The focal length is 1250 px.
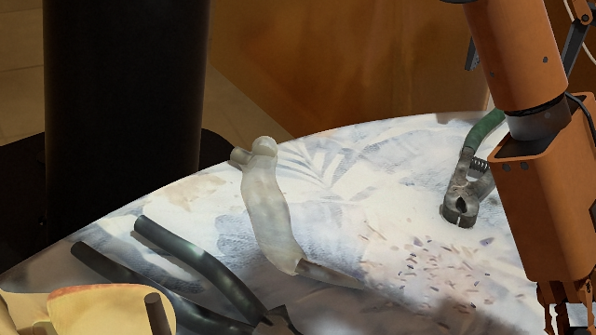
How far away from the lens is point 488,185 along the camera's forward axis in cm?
98.2

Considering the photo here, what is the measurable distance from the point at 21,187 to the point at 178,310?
0.677 metres

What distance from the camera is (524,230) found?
2.356 feet

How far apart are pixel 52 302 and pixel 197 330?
10.2cm

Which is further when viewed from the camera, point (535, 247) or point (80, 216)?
point (80, 216)

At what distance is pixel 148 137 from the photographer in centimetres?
118.7

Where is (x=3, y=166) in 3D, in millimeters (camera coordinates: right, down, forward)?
(-351, -2, 1493)

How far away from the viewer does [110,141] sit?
1.183 metres

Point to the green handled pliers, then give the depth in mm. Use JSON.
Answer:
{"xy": [462, 197], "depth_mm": 963}

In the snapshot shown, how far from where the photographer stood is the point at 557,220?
0.704 m

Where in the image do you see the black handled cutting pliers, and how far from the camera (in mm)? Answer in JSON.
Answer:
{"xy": [200, 262], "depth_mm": 879}

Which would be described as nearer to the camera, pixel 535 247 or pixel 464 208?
pixel 535 247

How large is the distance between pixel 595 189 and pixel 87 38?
544 mm

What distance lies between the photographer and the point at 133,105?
1.159m

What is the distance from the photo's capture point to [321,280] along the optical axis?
894mm

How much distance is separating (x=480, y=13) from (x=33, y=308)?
35.2 centimetres

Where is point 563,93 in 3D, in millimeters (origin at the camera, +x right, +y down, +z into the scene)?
(152, -42, 719)

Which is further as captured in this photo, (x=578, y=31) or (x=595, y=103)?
(x=578, y=31)

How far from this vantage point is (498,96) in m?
0.710
